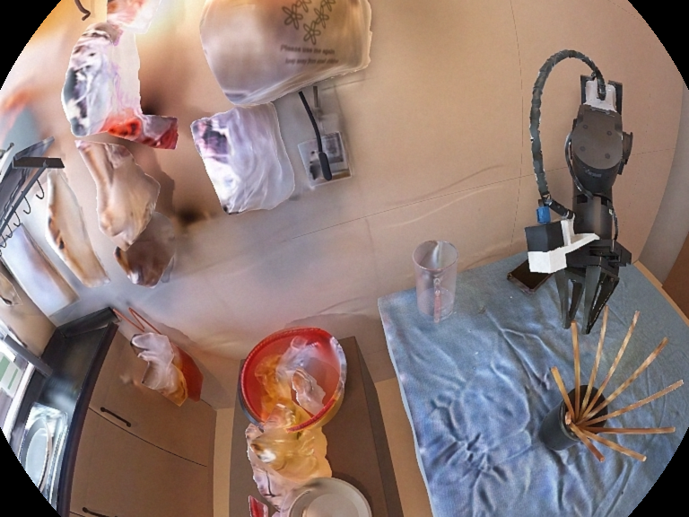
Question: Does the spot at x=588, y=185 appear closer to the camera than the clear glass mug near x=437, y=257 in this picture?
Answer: yes

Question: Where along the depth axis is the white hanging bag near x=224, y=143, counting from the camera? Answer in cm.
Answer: Roughly 33.2 cm from the viewpoint.

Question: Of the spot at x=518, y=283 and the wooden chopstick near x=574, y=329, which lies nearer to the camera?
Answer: Should be the wooden chopstick near x=574, y=329.

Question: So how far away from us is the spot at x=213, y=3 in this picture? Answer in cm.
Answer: I'd say 19.7 cm.

